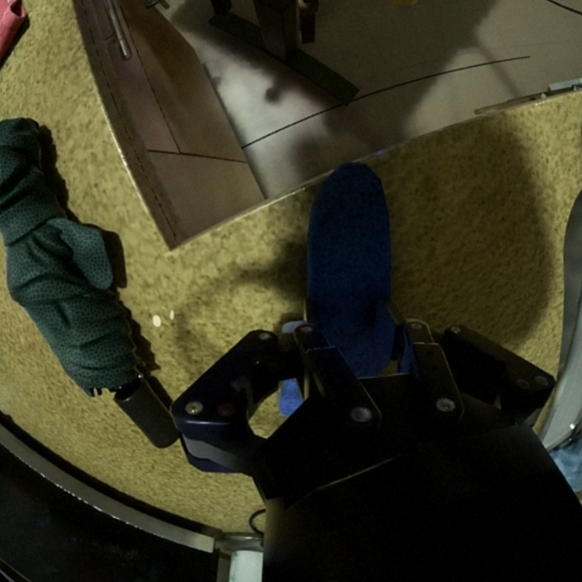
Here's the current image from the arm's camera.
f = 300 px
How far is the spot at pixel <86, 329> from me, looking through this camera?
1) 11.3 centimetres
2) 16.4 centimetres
2
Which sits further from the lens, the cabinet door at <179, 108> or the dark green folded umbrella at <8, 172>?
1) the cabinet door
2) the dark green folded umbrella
1
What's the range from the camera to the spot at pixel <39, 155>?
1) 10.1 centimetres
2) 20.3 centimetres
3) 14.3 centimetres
3
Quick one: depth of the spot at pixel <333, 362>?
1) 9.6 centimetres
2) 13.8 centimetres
1
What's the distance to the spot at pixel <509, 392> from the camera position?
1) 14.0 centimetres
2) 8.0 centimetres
2
